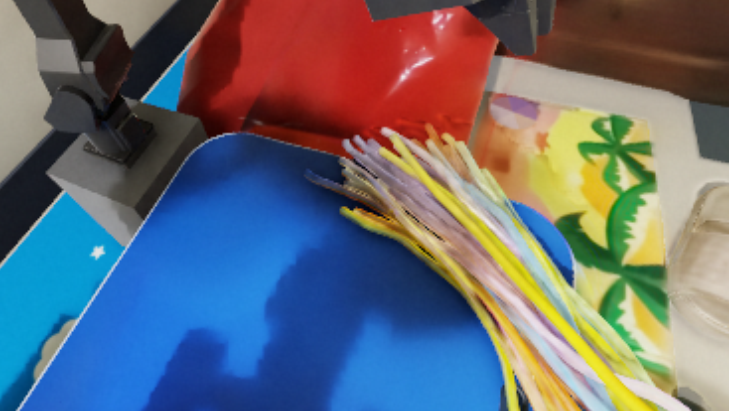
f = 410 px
**Estimate how far from the lens the long light blue tube located at column 592, row 384 is. Give it in cm. Digits only.**
32.7

**Along the viewing direction, how far away is the pale pink pipe cleaner located at column 455, row 253? Give it in cm. Digits only.**
37.1

**depth of the long orange tube located at column 497, row 314
Give it in cm. Digits only.**
35.5

**How long would a straight line from the pale pink pipe cleaner located at column 455, row 253 to the long light blue tube located at column 592, row 384 be? Give it in cm. Digits only.**
11.6

**Checking: how far is the long orange tube located at column 497, row 314 from the spot at pixel column 300, row 282? Give it in cm. Digits only.**
15.9

